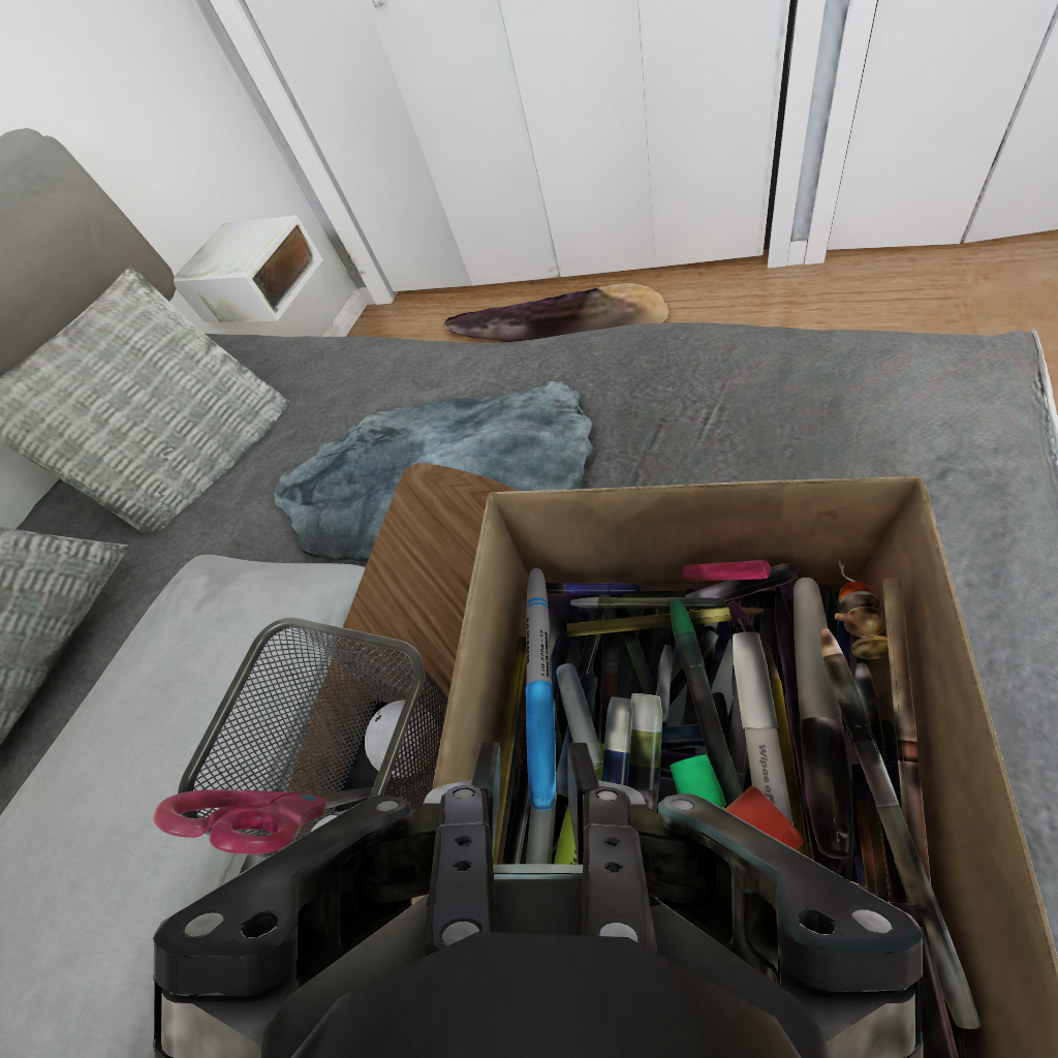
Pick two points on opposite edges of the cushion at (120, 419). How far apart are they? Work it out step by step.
Physical span ≈ 44.5 cm
Opposite edges: (66, 483), (198, 328)
Span in the image = √((198 - 66)² + (483 - 328)²) = 204 px
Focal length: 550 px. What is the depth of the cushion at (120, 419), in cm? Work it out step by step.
Distance = focal length × physical span / span in the image = 550 × 44.5 / 204 = 120.0 cm
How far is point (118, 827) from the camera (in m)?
0.594
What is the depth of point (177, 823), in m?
0.210
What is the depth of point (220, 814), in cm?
22.8
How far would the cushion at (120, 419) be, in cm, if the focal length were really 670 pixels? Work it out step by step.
Distance = focal length × physical span / span in the image = 670 × 44.5 / 204 = 146.2 cm
